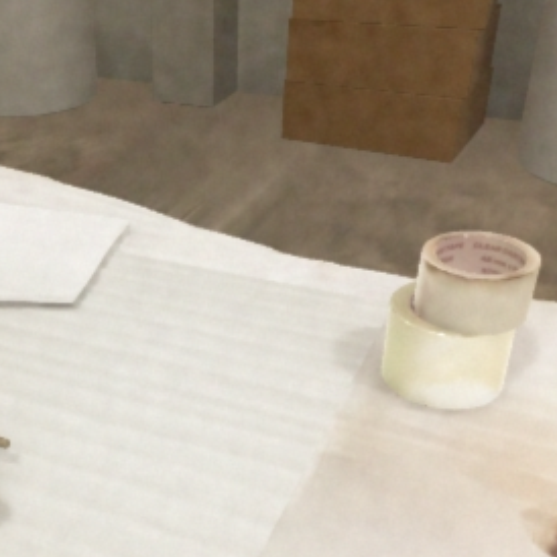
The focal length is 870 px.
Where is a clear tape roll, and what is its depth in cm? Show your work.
Position in the image: (470, 275)
Endpoints: (418, 273), (532, 292)
Size in pixels = sqrt((532 - 418)^2 + (292 - 273)^2) = 116 px
True size ≈ 8.8 cm
Distance from the camera = focal length * true size / size in pixels = 870 * 8.8 / 116 = 66.0 cm
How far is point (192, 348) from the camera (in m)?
0.83
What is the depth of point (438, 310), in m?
0.70
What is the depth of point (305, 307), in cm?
89.0
